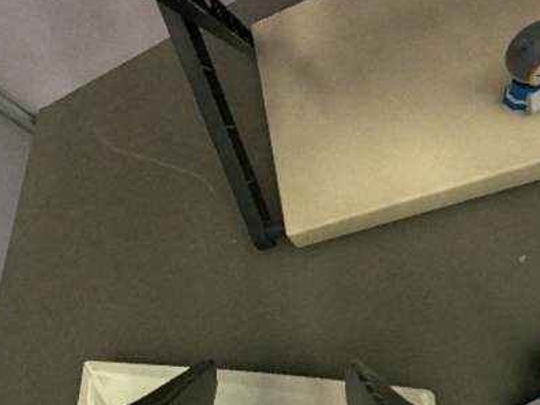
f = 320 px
How far is the point at (255, 274) to the dark grey toy at pixel (539, 42) in m?
The real-world distance between the point at (255, 274) and the dark grey toy at pixel (539, 42) is approximately 0.203 m.
How far from the camera would you say the point at (306, 201) is in m?
Looking through the camera, the point at (306, 201) is about 0.205 m away.
I'd like to know the distance between the point at (512, 128) and the point at (68, 390). Give it in m.
The actual distance between the point at (512, 128) and the point at (68, 390) is close to 0.341 m.
Could you estimate how far the dark grey toy at pixel (539, 42) is from the camera in m?
The distance from the camera to the dark grey toy at pixel (539, 42) comes out to 0.145 m.
Distance of the point at (512, 128) from the lens in m?
Looking through the camera, the point at (512, 128) is about 0.175 m away.
Check the photo: how much farther is the point at (255, 274) than the point at (192, 15) in m?
The point at (255, 274) sits deeper in the scene than the point at (192, 15), by 0.039 m.
